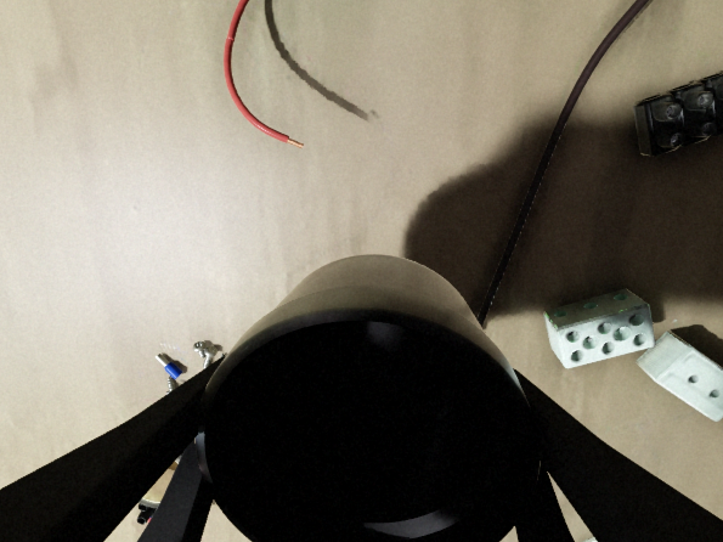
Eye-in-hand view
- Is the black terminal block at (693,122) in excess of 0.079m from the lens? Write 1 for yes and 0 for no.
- 1
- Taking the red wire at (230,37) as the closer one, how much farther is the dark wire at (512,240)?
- 0.030m
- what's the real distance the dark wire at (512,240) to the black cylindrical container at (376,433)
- 0.096m
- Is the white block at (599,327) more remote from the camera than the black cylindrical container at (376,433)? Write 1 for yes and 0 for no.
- 1
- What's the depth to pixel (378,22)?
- 0.154m
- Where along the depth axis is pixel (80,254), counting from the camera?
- 0.196m
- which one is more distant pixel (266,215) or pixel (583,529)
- pixel (583,529)
